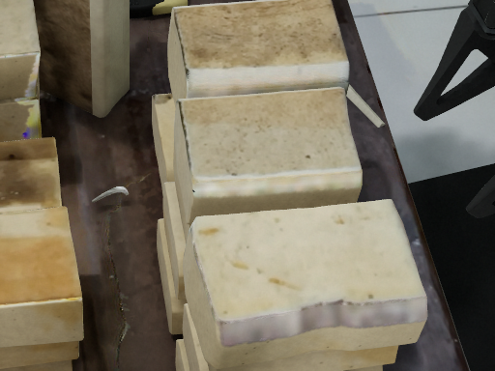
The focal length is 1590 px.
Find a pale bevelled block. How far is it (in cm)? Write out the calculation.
Position in the image: (350, 255)
Edge pixels: (185, 295), (416, 265)
Apparent size = sqrt((416 - 185)^2 + (295 - 265)^2) = 233 px
True size ≈ 16.1 cm
Depth = focal length * true size / apparent size = 1590 * 16.1 / 233 = 109.9 cm
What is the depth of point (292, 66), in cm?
121.1
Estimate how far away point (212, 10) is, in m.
1.246
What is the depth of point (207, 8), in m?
1.247
